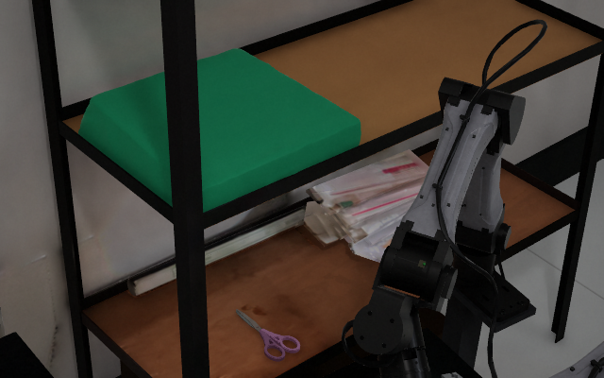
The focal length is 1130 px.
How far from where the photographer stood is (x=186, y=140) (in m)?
1.346

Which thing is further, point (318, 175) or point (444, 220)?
point (318, 175)

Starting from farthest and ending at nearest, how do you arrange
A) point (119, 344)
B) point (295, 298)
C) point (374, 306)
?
point (295, 298)
point (119, 344)
point (374, 306)

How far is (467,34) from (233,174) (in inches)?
26.26

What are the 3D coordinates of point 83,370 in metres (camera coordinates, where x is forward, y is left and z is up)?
(1.869, 0.360, -0.299)

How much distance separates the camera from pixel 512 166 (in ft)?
7.297

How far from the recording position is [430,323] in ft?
6.508

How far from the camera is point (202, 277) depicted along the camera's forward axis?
1474 millimetres

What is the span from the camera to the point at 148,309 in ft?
6.029

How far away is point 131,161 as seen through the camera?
4.910 feet

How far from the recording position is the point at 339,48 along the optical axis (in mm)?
1867

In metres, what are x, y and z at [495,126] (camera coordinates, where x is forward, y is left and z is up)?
(1.389, -0.237, 0.077)

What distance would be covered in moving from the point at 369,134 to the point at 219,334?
1.353 feet

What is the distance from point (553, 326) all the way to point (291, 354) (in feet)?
2.479

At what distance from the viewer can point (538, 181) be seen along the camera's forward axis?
7.175 ft

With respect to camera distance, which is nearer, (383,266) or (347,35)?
(383,266)

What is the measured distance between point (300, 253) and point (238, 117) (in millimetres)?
491
